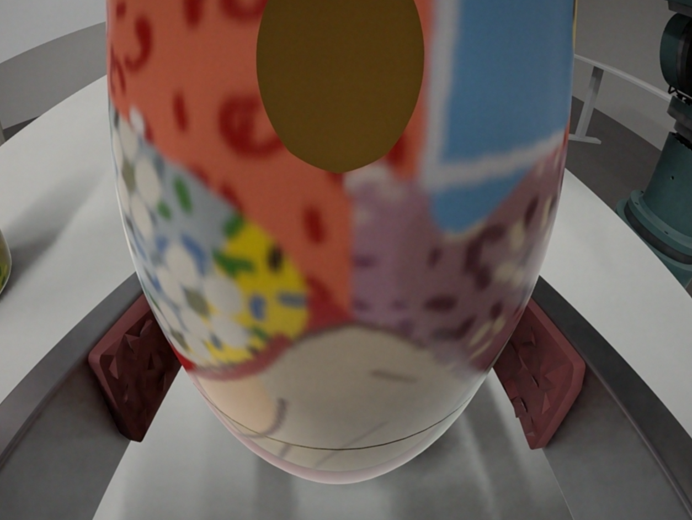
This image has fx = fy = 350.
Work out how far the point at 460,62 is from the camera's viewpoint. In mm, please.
Around 15 millimeters
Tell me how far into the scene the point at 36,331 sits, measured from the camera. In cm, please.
Around 11.8 centimeters
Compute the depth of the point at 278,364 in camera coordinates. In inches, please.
Around 1.0 inches
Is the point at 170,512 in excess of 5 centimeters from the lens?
Yes
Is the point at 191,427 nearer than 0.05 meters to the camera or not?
No
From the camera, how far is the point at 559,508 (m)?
Around 0.077 meters
